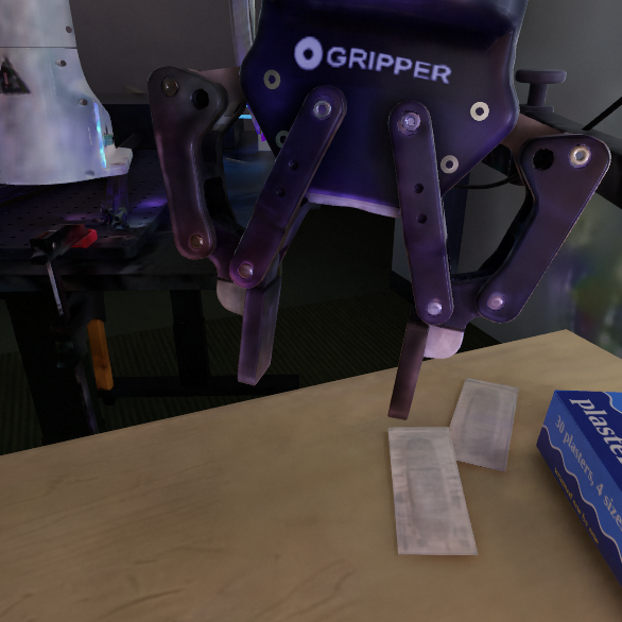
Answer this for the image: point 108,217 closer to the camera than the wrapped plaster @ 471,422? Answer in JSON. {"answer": false}
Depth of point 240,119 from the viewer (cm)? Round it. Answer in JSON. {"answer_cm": 139}
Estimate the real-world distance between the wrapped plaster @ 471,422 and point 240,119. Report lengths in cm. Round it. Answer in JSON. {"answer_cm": 119}
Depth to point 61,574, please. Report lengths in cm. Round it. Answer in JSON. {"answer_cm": 25}
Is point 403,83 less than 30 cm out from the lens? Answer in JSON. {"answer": true}
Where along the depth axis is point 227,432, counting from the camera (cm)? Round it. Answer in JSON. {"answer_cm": 34}
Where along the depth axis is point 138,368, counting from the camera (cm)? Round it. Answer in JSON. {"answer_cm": 193}
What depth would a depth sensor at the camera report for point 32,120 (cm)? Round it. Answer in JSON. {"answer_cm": 66}
